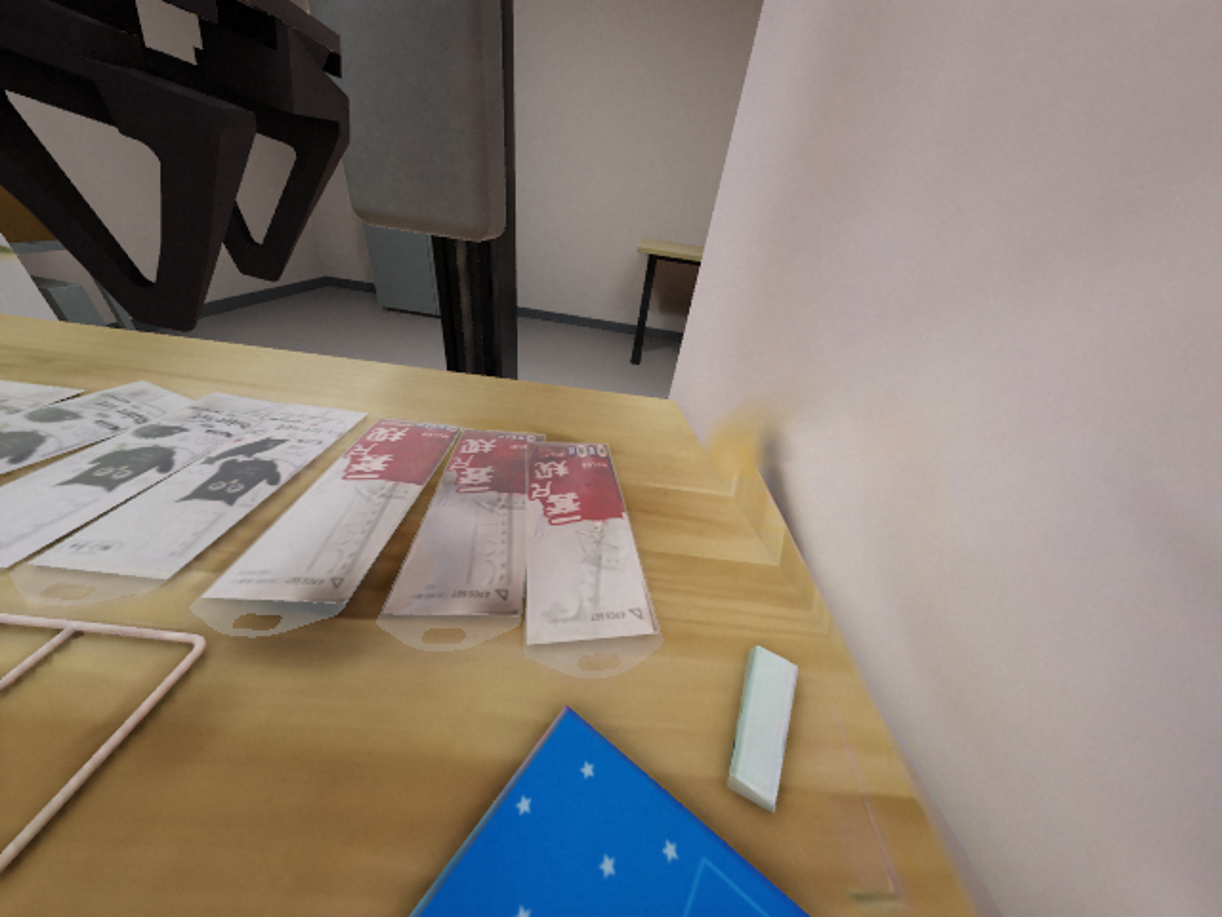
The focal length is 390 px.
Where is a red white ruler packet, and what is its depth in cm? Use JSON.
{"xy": [600, 587], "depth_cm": 25.7}
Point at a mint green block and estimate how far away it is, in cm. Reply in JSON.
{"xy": [762, 772], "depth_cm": 17.9}
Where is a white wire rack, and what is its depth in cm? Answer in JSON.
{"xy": [73, 786], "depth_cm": 15.0}
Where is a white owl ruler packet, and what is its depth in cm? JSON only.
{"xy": [132, 457], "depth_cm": 30.0}
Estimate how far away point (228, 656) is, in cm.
19.9
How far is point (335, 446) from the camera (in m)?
0.352
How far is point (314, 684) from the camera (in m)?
0.193
